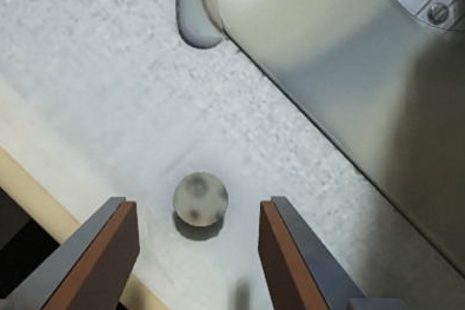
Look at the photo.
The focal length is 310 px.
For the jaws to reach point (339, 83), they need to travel 2.1 in to the right, 1.4 in up and 1.9 in forward.
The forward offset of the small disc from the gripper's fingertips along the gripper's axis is 1.2 in.
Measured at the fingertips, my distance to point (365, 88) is 3.4 in.
